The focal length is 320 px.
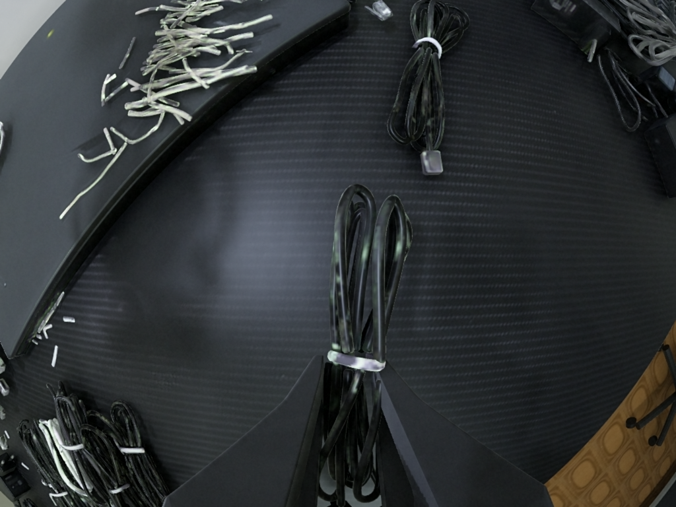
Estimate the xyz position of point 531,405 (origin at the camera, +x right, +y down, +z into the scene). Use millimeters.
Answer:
(127, 100, 165)

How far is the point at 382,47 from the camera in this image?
6.66 inches

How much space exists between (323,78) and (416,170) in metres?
0.078

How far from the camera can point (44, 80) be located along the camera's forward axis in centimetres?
14.8

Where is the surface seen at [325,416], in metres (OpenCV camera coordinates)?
(-0.004, 0.056, 0.100)

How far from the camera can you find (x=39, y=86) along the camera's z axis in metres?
0.148

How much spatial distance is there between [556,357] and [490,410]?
57mm

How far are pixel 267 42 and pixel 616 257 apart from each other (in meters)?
0.267

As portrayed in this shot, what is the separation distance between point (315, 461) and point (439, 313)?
0.109 meters

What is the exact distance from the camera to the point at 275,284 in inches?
6.57

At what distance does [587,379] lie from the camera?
16.5 centimetres

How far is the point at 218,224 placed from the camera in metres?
0.167

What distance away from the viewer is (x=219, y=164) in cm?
16.8

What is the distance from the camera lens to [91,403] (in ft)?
0.543
